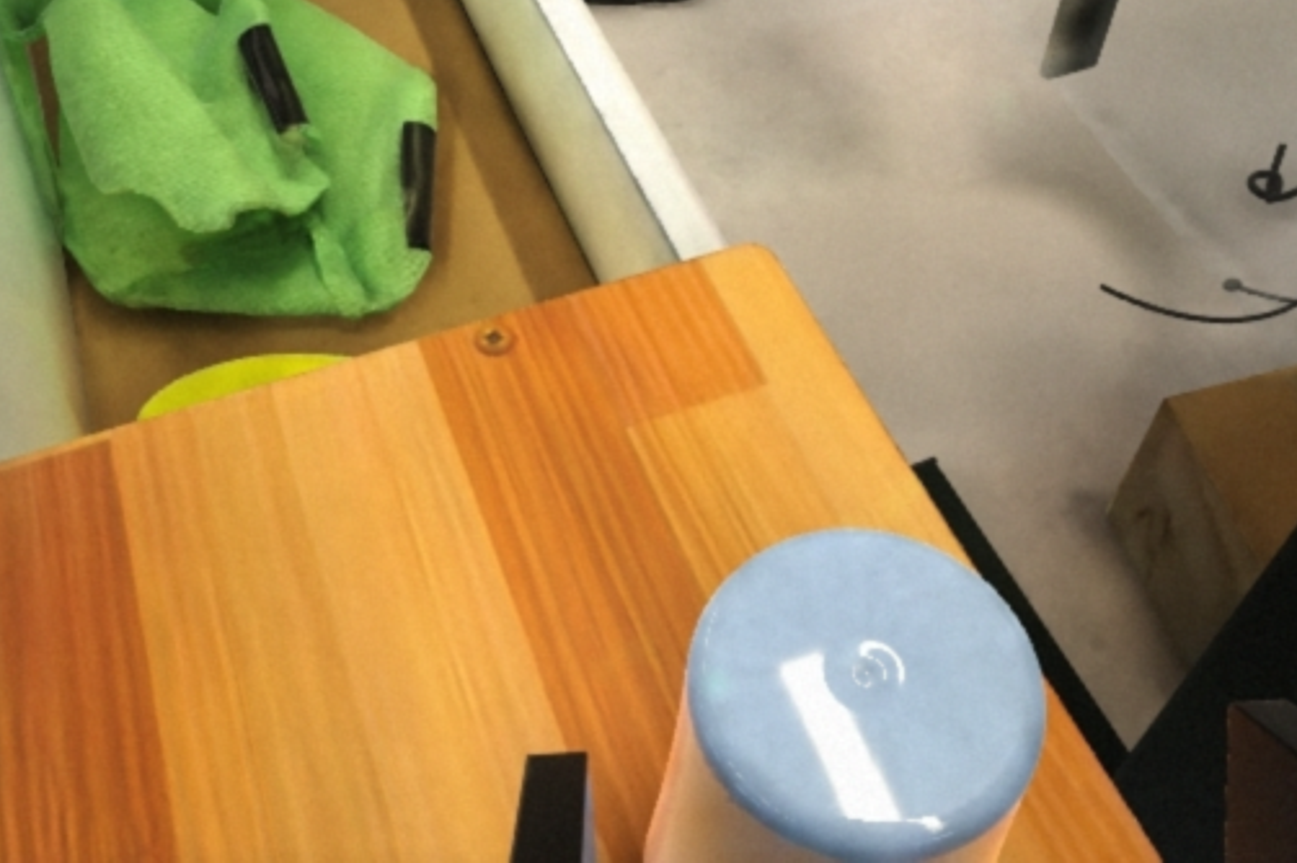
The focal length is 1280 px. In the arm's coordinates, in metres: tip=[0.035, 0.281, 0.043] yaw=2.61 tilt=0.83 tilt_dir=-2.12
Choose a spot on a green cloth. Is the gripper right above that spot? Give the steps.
Green cloth: at (269, 130)
Spot straight below the gripper: (857, 854)
Error right in the image ≈ -0.132 m
Error up in the image ≈ 0.250 m
Image right, in the arm's axes = (cos(yaw), sin(yaw)) = (cos(2.61), sin(2.61)) = (-0.862, 0.507)
Image up, in the arm's axes = (-sin(yaw), cos(yaw)) = (-0.507, -0.862)
Move = error right × image right + error up × image up = -0.132 × (-0.862, 0.507) + 0.250 × (-0.507, -0.862) = (-0.013, -0.282) m
New position = tip + move = (0.035, 0.281) + (-0.013, -0.282) = (0.022, -0.001) m
Length of the move = √((-0.013)² + (-0.282)²) = 0.282 m
Lined up (within 0.02 m)? 0.282 ≥ 0.02, so no
